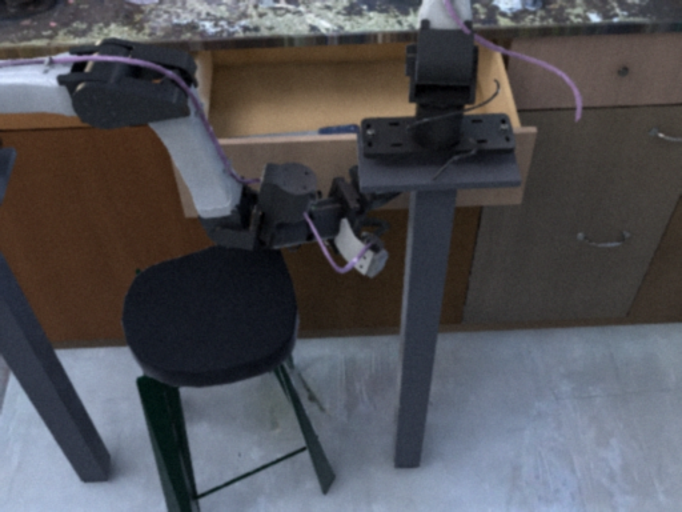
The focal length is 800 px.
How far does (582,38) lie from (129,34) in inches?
28.94

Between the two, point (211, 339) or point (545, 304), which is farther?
point (545, 304)

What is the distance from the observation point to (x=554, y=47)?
4.356ft

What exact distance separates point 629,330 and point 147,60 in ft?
4.819

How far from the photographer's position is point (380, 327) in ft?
6.430

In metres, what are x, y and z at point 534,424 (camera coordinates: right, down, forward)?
(0.440, 0.383, 1.828)

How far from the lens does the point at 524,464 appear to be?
1.767 meters

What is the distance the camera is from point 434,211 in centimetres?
112.1

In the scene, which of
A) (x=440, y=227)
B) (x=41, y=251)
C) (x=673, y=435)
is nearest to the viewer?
(x=440, y=227)

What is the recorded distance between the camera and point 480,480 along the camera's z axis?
174.5 centimetres

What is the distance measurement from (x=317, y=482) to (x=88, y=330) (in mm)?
647

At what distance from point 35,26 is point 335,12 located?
489 mm

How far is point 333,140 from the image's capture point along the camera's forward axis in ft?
3.814

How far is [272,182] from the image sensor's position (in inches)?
40.57

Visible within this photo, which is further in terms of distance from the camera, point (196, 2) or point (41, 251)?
point (41, 251)

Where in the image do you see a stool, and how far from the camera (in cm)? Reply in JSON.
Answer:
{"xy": [176, 487], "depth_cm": 153.7}

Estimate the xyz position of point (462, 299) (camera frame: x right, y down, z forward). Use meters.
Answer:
(0.282, 0.100, 1.864)

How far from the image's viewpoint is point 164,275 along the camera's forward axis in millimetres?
1390
